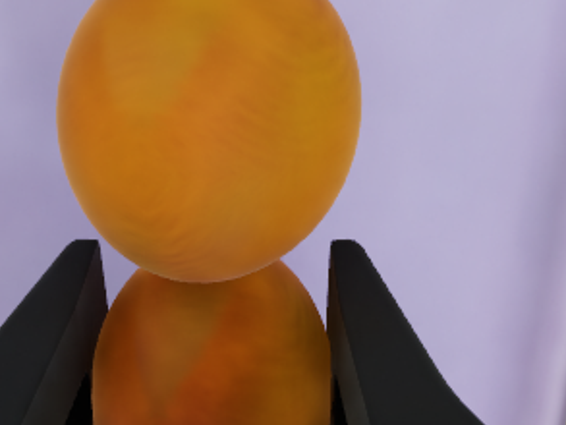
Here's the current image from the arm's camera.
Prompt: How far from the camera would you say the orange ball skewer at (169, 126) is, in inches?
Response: 3.9 in

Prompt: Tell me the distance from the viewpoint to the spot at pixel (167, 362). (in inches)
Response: 4.6 in

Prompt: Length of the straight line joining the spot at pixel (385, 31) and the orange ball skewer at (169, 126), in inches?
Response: 2.9 in

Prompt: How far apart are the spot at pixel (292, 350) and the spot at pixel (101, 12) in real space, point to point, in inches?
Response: 1.6 in

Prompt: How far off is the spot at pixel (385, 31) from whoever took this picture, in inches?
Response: 6.6 in

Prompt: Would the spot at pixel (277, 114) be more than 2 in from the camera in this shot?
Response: Yes

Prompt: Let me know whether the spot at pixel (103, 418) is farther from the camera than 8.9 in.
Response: No

